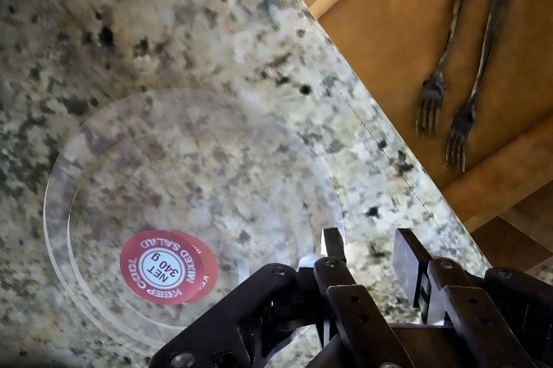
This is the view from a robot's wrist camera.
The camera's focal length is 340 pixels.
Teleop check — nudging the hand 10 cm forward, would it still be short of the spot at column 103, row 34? nope
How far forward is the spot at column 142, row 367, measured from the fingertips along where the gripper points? 7.4 cm
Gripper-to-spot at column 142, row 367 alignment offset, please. 16.7 cm left, 14.7 cm down
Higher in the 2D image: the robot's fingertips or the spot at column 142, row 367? the robot's fingertips
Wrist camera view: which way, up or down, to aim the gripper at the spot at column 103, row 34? up
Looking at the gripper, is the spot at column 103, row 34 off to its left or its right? left
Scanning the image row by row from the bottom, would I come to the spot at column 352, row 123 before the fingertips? nope
